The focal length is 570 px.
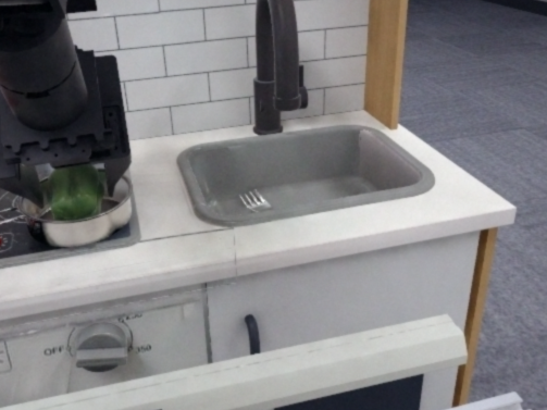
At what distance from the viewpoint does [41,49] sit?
1.069 ft

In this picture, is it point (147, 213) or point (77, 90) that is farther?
point (147, 213)

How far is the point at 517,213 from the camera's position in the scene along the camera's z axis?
1.753 m

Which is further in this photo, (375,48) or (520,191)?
(520,191)

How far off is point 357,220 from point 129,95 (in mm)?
312

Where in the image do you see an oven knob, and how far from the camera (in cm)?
(89, 353), 44.5 cm

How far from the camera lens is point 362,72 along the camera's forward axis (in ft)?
2.362

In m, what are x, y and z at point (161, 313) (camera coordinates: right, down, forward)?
(-0.093, 0.089, 0.470)

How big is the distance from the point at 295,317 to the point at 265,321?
0.090 ft

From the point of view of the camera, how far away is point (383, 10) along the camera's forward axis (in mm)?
648

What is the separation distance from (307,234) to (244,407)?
0.177m

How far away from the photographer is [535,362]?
1232 millimetres

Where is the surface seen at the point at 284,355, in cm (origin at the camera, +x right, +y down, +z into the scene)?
(0.6, 9.3, 36.1)

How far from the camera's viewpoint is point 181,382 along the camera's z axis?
1.128 feet

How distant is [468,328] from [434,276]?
0.096 metres

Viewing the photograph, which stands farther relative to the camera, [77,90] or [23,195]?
[23,195]

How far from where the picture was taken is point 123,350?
1.493ft

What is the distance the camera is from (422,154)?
0.621m
